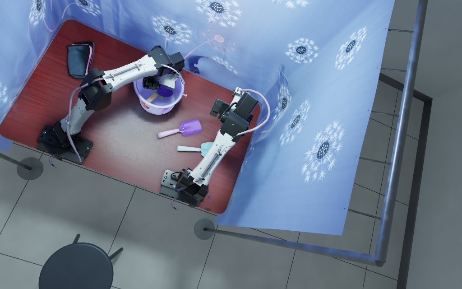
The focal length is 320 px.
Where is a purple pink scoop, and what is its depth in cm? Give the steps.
Position in the image: (190, 129)
Edges: (157, 134), (200, 125)
Size in pixels = sqrt((200 - 157)**2 + (134 - 125)**2) = 44 px
Actual size ~ 20.7 cm
Depth = focal length * actual size / size in pixels = 320 * 20.7 / 44 = 150.5 cm
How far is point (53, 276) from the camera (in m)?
1.459
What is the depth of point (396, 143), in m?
0.649
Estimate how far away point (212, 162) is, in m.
0.952
